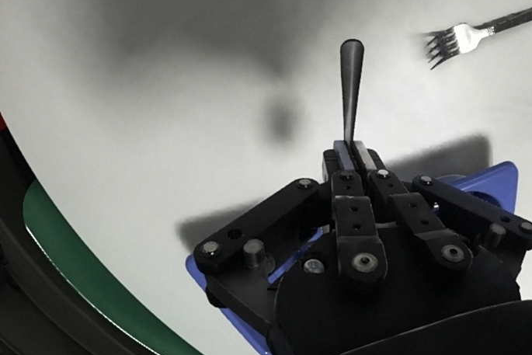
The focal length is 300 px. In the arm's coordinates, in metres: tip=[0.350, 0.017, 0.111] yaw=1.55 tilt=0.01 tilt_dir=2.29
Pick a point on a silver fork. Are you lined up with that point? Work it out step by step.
Silver fork: at (470, 36)
Where the gripper would land: (329, 110)
Offset right in the image ≈ 0.126 m
Offset up in the image ≈ 0.074 m
Image right, in the arm's axes = (cos(yaw), sin(yaw)) = (cos(1.55), sin(1.55)) = (0.021, 1.000)
Image up, in the arm's axes = (-sin(yaw), cos(yaw)) = (-1.000, 0.021)
Move = offset right × image right + offset up × image up = 0.126 × (0.021, 1.000) + 0.074 × (-1.000, 0.021) = (-0.071, 0.128) m
New position = tip + move = (0.350, 0.017) + (-0.071, 0.128) = (0.279, 0.145) m
Distance to move = √((-0.071)² + 0.128²) = 0.146 m
Lined up (within 0.02 m)? 0.146 ≥ 0.02, so no
